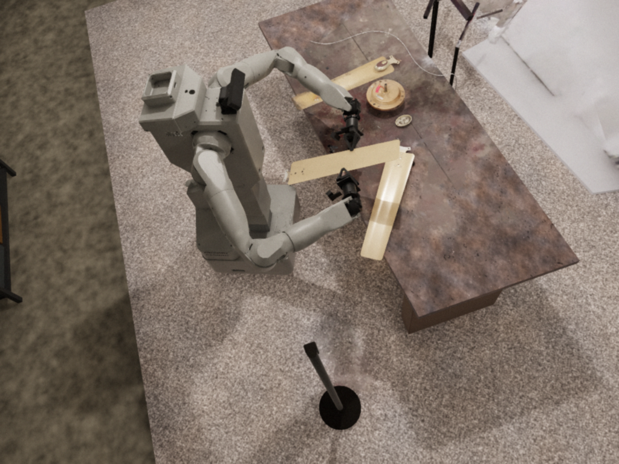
Input: Answer this for the image: the beige fan blade at <374, 154> closer to the camera than the spot at <99, 314>?
Output: Yes.
Input: Tell me how far it is between the tan motor housing at <385, 90> and the beige fan blade at <374, 154>. Measure in meters.
Output: About 0.55 meters.
Input: Does the spot at <97, 307> appear closer to the camera than the tan motor housing at <385, 90> in this picture?
Output: No.
Input: From the camera's point of view, how much farther is the spot at <277, 61> than the spot at <244, 254> (meters)?
Output: About 0.53 meters.
